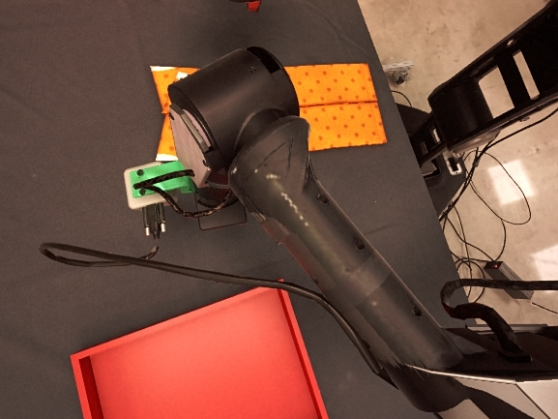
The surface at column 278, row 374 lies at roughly 48.5 centimetres from the camera.
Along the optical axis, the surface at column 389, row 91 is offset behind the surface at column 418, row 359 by 47.8 centimetres.
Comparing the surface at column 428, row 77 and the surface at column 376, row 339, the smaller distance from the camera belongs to the surface at column 376, row 339.
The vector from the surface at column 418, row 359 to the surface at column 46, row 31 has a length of 68.2 centimetres.
